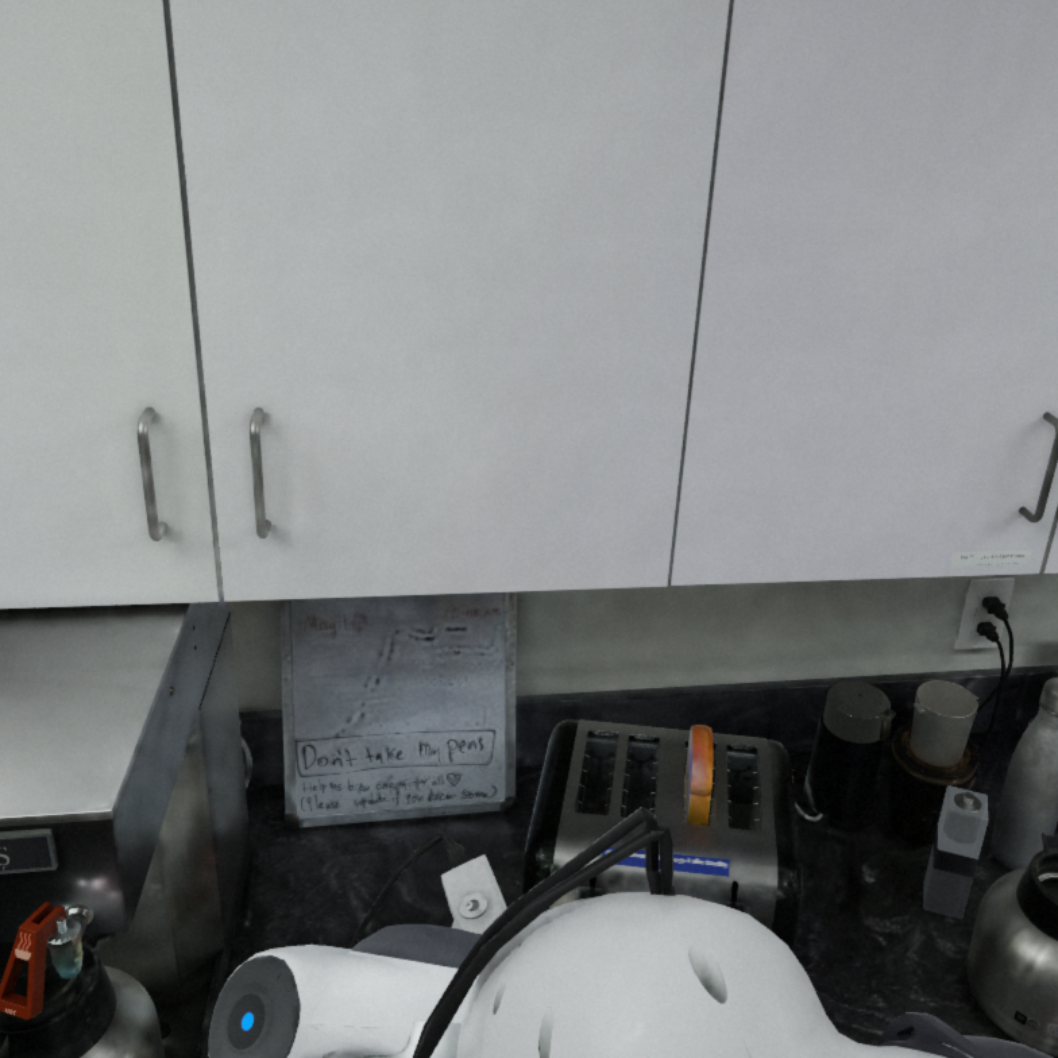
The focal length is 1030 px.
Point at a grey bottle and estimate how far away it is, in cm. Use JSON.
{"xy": [1041, 786], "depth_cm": 124.1}
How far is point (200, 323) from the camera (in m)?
0.792
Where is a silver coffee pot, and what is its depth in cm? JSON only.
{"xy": [1030, 987], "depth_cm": 104.0}
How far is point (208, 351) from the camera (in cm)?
80.2
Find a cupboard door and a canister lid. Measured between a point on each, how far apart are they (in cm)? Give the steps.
Cupboard door: at (429, 23), depth ≈ 74.1 cm
Canister lid: at (844, 705), depth ≈ 130.6 cm
Difference across the image ≈ 74.6 cm
Depth difference = 130.6 - 74.1 = 56.5 cm
Total distance = √(difference across the image² + depth difference²) = √(74.6² + 56.5²) = 93.6 cm
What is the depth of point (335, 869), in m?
1.210
